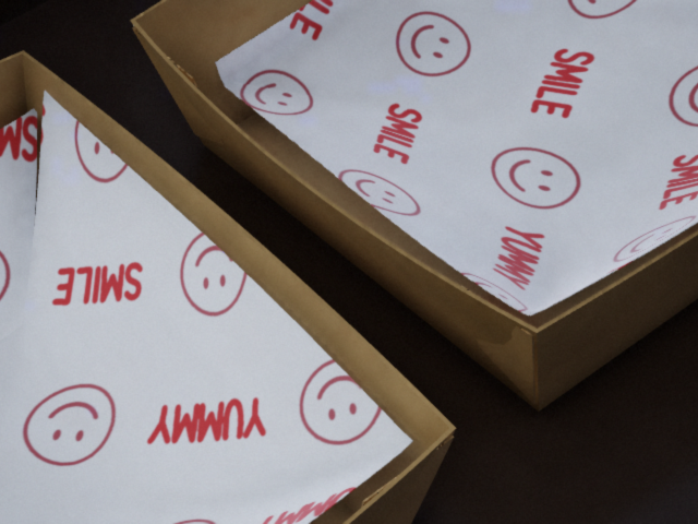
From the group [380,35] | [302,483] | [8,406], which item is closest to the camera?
[302,483]

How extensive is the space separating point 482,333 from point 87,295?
8.1cm

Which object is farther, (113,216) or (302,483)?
(113,216)

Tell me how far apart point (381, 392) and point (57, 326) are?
3.13 inches

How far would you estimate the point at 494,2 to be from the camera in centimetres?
52.1

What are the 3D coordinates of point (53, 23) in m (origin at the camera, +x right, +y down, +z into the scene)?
(-0.070, -0.057, 0.539)

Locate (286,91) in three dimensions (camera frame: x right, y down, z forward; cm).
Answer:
(-1.4, -3.8, 50.0)

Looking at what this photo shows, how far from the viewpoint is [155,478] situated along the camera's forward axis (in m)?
0.430

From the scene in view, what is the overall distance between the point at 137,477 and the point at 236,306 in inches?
1.48

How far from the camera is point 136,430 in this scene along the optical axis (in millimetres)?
437

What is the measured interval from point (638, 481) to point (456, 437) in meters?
0.036

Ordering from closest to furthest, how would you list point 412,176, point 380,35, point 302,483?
point 302,483
point 412,176
point 380,35

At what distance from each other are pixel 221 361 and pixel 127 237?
3.7 cm

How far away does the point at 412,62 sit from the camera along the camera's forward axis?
0.509 m

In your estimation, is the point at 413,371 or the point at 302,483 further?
the point at 413,371

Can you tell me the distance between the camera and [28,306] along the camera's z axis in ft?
1.508

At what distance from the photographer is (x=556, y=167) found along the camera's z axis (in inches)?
19.22

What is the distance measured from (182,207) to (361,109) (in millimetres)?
68

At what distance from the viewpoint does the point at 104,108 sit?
516 mm

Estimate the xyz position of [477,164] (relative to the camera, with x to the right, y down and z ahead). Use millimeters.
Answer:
(28, -21, 488)

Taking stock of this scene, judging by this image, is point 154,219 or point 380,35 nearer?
point 154,219

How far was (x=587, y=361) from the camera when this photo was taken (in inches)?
17.36

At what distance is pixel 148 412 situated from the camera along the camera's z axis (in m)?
0.437
